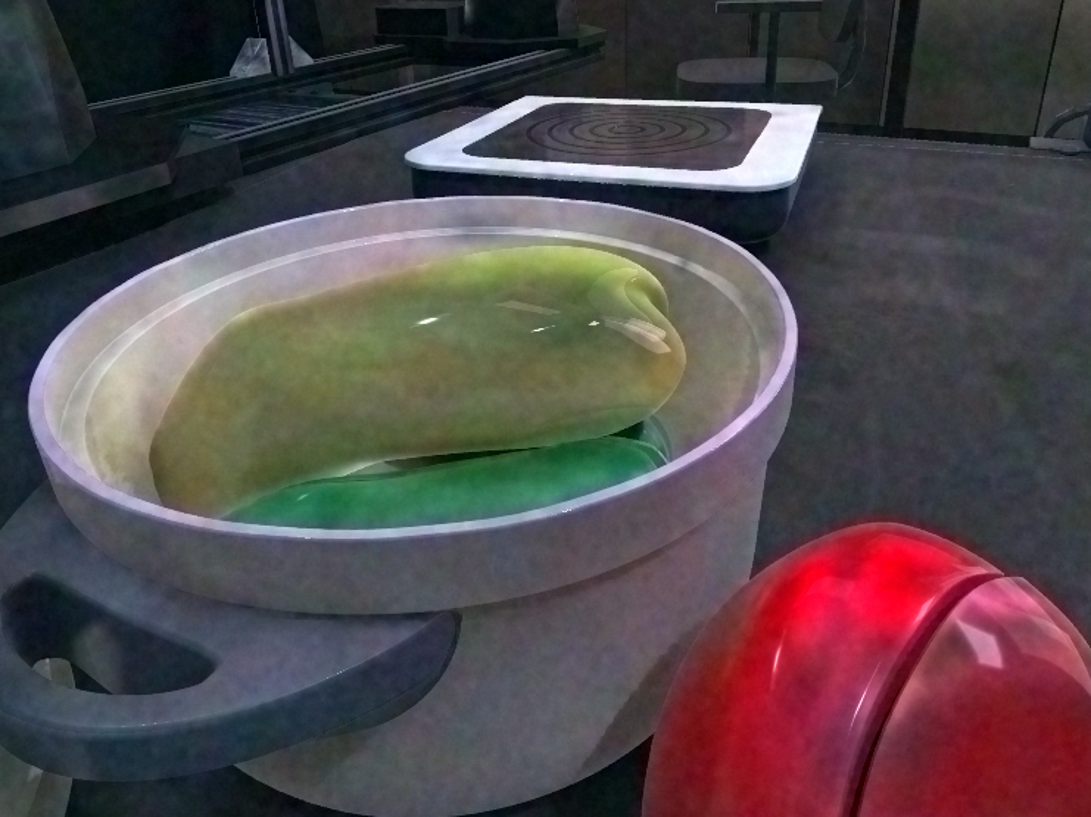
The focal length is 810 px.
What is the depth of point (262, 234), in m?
0.171
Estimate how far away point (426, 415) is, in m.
0.119
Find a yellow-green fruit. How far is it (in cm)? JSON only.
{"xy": [486, 312], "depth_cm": 11.6}
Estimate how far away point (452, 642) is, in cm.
9.0
